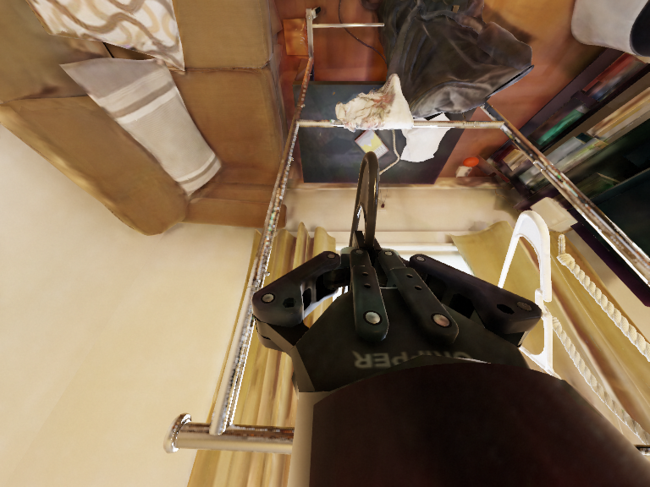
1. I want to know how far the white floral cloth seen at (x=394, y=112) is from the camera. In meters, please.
~0.642 meters
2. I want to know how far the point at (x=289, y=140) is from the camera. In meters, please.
~0.574 meters
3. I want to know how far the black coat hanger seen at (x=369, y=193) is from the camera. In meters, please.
~0.127 meters
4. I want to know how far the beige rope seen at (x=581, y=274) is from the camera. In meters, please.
~0.313 meters
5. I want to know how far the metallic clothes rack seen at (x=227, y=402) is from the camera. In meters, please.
~0.237 meters
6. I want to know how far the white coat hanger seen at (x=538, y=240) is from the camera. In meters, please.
~0.202 meters
